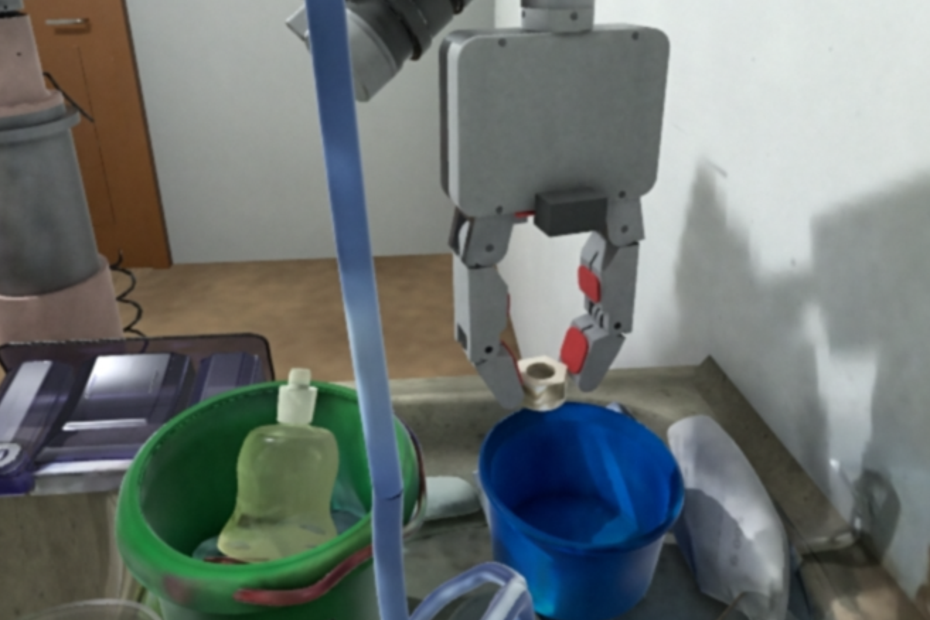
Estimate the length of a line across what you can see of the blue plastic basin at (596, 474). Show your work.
Physical span: about 15.4 cm
Edges: (489, 527), (683, 494)
Span in the image = sqrt((683 - 489)^2 + (527 - 494)^2) = 197 px
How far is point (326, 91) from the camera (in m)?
0.098
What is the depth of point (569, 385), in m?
0.764
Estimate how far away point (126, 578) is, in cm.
54.1
